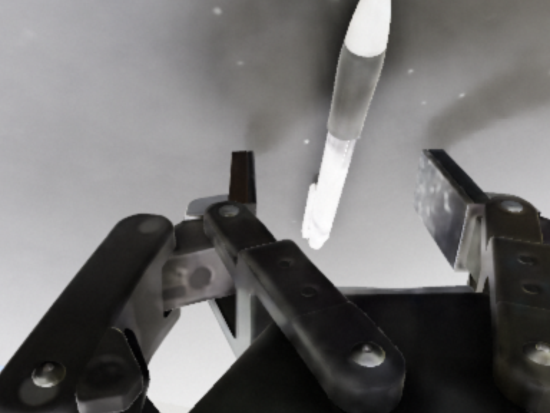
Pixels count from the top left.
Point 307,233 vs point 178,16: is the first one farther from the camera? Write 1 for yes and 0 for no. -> 1
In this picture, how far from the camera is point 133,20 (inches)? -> 5.1 inches
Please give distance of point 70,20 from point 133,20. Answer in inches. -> 0.6 inches
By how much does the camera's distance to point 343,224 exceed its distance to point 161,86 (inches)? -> 3.2 inches
